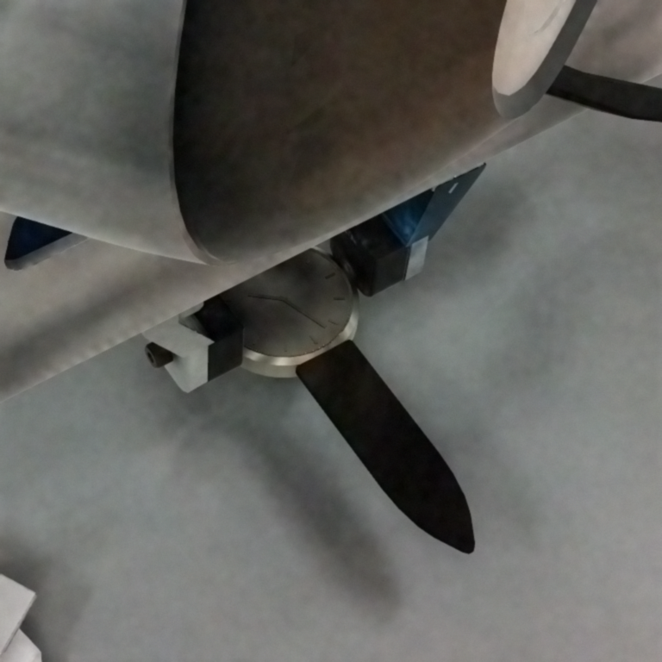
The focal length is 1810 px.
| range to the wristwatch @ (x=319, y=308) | 41 centimetres. |
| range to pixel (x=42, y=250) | 31 centimetres. |
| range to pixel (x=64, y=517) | 41 centimetres. |
